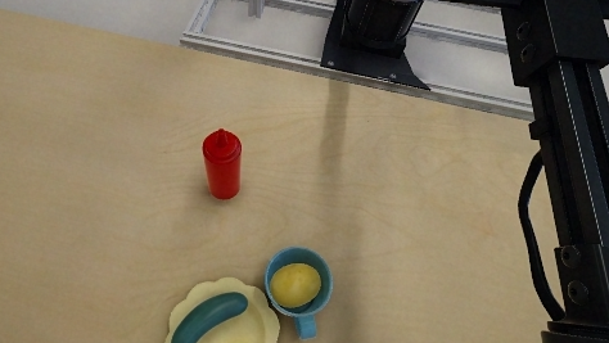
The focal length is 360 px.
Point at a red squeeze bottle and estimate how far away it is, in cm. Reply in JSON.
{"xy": [229, 158], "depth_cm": 30.5}
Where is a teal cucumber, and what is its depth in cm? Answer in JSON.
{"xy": [202, 317], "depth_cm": 29.0}
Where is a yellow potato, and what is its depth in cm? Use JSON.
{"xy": [301, 284], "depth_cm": 30.0}
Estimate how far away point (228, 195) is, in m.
0.37
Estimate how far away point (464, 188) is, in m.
0.41
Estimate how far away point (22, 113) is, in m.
0.42
